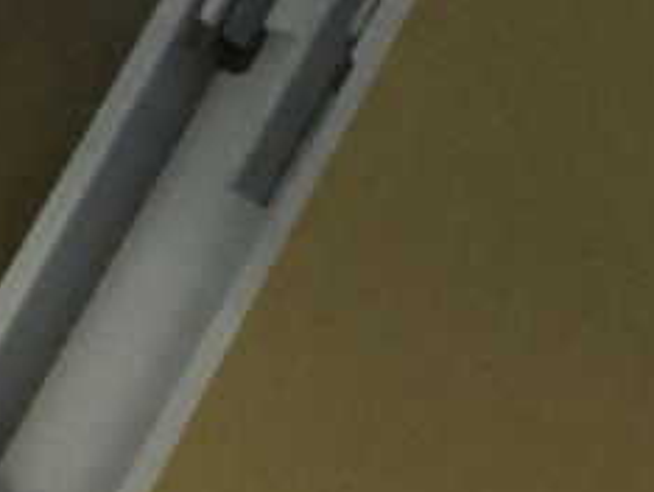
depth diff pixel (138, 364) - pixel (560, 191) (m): 0.086
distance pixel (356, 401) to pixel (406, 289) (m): 0.008
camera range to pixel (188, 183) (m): 0.177
